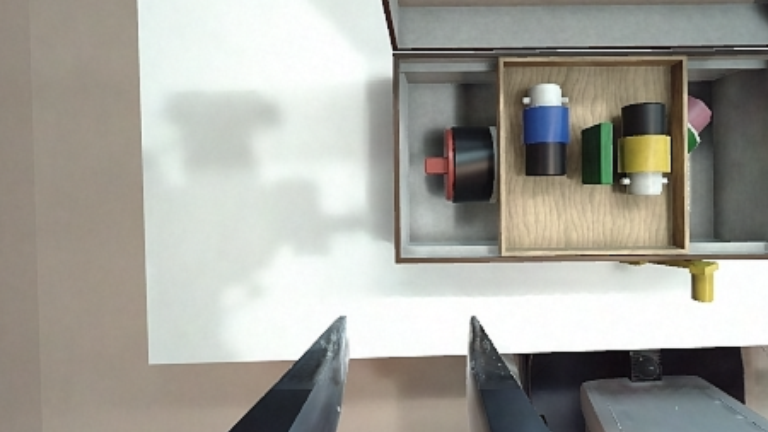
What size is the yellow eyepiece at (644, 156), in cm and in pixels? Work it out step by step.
Real span ≈ 6.1 cm
Edges: (644, 102), (644, 194)
Span in pixels = 194 − 102 = 92 px
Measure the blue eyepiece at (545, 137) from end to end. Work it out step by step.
Real span ≈ 6.1 cm
Edges: (545, 84), (545, 175)
Span in pixels = 175 − 84 = 91 px
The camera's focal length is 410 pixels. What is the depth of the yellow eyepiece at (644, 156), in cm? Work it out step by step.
Distance from the camera = focal length × real span / span in pixels = 410 × 6.1 / 92 = 27.2 cm
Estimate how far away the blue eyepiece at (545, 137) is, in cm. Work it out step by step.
Distance from the camera = focal length × real span / span in pixels = 410 × 6.1 / 91 = 27.5 cm
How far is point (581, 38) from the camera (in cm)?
28.9
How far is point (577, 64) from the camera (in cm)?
29.4
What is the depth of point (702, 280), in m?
0.286
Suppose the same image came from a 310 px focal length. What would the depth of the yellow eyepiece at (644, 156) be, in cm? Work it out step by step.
Distance from the camera = focal length × real span / span in pixels = 310 × 6.1 / 92 = 20.6 cm
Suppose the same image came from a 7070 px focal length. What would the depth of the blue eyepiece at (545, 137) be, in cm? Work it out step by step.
Distance from the camera = focal length × real span / span in pixels = 7070 × 6.1 / 91 = 473.9 cm
